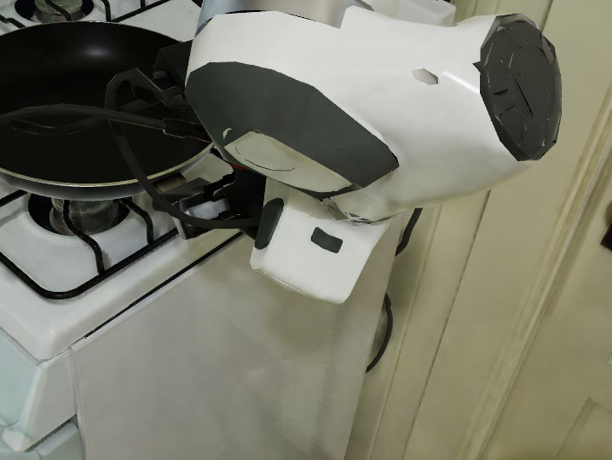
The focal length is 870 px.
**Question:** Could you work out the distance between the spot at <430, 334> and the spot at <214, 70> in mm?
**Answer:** about 987 millimeters

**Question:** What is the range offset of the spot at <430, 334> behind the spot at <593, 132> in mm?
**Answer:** about 341 millimeters

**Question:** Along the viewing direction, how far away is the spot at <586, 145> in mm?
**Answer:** about 990 millimeters

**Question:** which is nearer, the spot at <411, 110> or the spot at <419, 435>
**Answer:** the spot at <411, 110>

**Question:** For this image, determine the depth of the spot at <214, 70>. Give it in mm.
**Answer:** about 397 millimeters

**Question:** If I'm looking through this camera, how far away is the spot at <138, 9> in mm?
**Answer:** about 1112 millimeters

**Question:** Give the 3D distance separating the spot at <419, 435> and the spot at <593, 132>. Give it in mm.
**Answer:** about 646 millimeters

